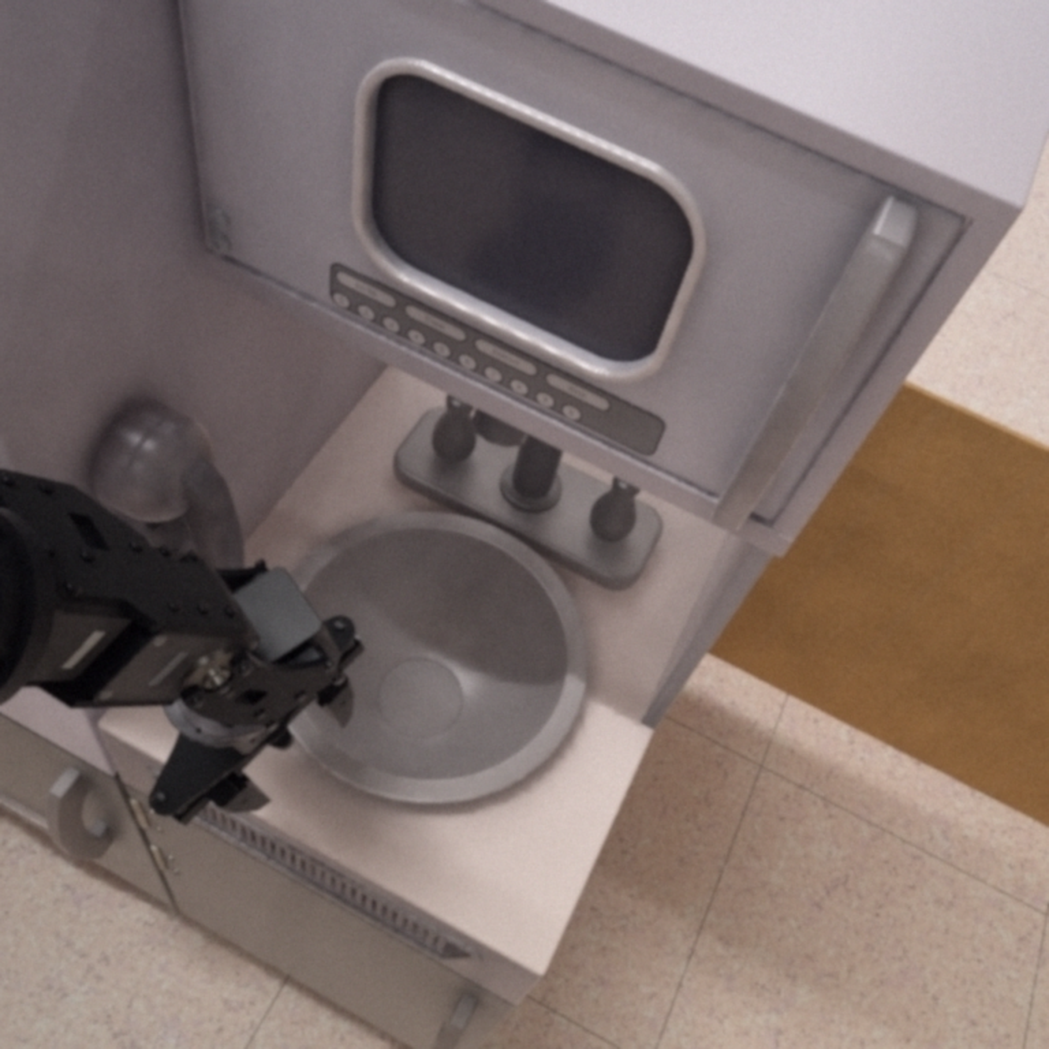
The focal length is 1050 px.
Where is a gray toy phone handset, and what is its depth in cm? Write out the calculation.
Location: (145, 459)
Edge pixels: (108, 435), (236, 511)
Apparent span = √((236 − 108)² + (511 − 435)²) = 149 px
Actual span ≈ 5.8 cm
Depth = focal length × actual span / apparent span = 1050 × 5.8 / 149 = 40.9 cm
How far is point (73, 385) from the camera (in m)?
0.370
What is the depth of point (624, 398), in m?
0.364
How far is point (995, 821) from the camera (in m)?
1.071
